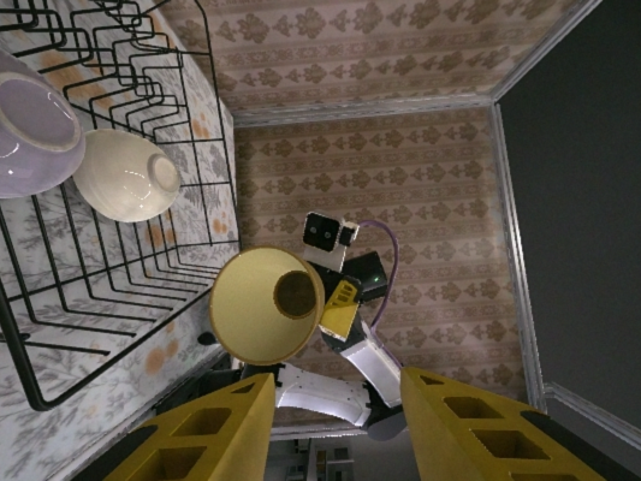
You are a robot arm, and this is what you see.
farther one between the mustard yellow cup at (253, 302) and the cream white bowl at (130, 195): the cream white bowl
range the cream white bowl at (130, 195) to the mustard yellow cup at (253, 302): 20.9 centimetres
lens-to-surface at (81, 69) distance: 29.5 centimetres
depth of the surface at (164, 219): 41.7 centimetres
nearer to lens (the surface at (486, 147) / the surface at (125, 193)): the surface at (125, 193)
